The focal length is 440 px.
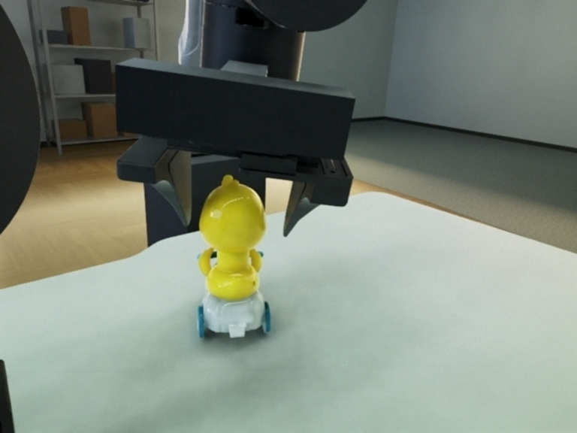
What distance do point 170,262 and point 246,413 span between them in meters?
0.225

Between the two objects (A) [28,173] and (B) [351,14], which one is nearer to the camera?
(A) [28,173]

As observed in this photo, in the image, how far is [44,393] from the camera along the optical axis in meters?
0.284

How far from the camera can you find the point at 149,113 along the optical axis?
0.557 feet

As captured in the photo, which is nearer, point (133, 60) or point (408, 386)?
point (133, 60)

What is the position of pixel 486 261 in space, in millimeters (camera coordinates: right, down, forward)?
(226, 52, 505)

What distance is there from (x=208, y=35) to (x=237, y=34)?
0.77 inches

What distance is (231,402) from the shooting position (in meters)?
0.284

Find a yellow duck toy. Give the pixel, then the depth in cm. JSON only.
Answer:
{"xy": [232, 224], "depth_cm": 31.6}

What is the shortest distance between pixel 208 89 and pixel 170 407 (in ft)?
0.674

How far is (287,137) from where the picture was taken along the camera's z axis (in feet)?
0.574

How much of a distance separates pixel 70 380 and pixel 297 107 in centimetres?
24.7

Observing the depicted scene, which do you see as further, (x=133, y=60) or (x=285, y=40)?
(x=285, y=40)

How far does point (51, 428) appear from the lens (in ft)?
0.848

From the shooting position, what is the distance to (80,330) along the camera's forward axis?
34.8cm

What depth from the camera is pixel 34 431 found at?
256 mm

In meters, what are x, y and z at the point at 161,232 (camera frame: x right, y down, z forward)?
(-0.198, 0.025, 0.695)

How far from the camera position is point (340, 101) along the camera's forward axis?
170 millimetres
